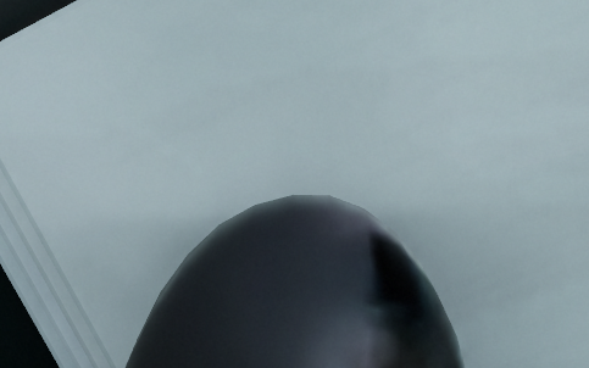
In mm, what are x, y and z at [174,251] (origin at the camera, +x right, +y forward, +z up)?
(-33, 148, -19)

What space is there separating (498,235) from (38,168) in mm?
126

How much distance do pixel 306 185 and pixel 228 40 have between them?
4.3 centimetres

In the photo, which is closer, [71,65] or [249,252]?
[249,252]

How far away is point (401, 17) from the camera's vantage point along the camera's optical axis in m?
0.14

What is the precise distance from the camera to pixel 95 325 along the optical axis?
151 millimetres

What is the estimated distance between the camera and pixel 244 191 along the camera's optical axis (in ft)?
0.48

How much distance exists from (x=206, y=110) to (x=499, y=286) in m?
0.09

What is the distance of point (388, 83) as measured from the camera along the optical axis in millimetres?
141

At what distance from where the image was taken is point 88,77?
0.14 metres

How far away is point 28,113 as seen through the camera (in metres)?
0.14

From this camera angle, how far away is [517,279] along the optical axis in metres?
0.15

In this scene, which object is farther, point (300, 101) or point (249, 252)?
point (300, 101)

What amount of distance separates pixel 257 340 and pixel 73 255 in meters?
0.09

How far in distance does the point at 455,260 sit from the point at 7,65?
13.0cm

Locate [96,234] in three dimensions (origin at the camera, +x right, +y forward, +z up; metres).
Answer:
(-0.055, 0.147, -0.014)

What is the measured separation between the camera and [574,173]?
0.475 feet

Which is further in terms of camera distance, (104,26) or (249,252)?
(104,26)

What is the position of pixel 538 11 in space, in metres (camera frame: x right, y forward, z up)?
(0.061, 0.139, 0.043)

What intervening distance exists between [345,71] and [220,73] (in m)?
0.03

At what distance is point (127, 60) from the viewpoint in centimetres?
14.0
